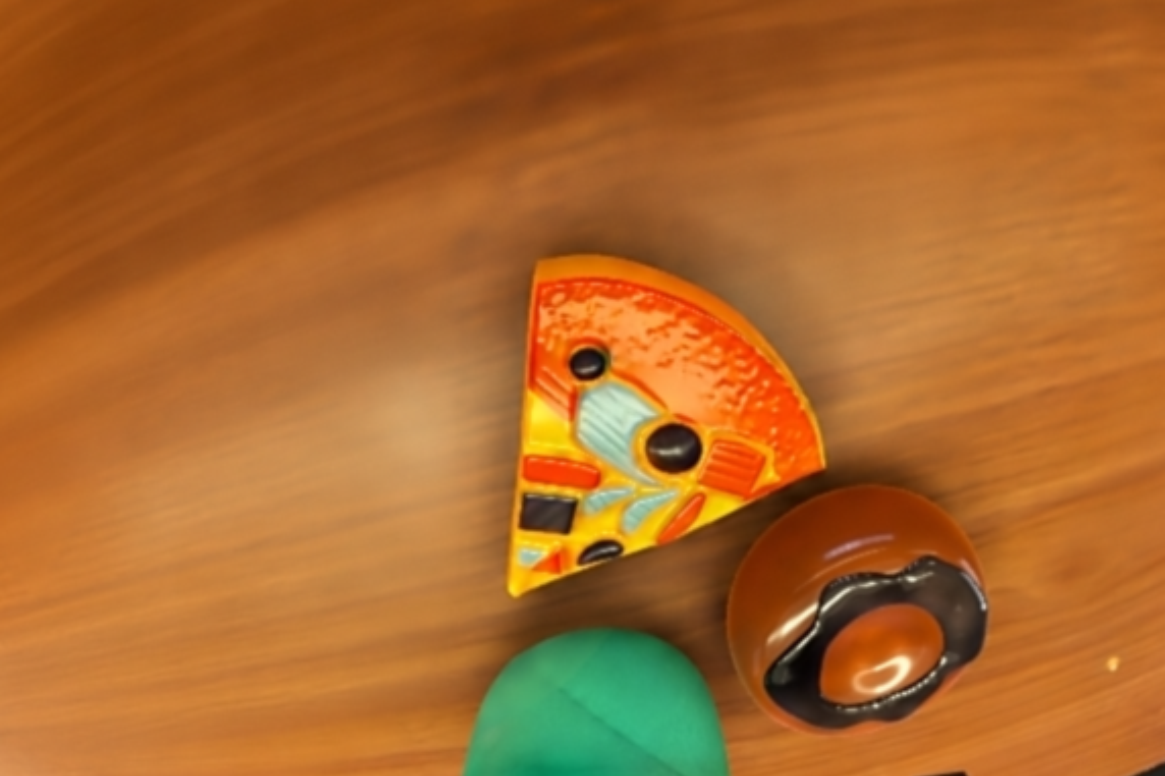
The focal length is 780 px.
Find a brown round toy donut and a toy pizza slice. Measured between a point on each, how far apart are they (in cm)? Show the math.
Brown round toy donut: at (821, 642), depth ~ 14.6 cm
Toy pizza slice: at (636, 341), depth ~ 12.9 cm
Gap across the image ~ 6.9 cm
Depth gap = 14.6 - 12.9 = 1.7 cm
Distance = sqrt(gap across the image**2 + depth gap**2) = sqrt(6.9**2 + 1.7**2) = 7.1 cm
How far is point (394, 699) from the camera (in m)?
0.196
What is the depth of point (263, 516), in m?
0.169
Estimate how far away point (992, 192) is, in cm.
12.4
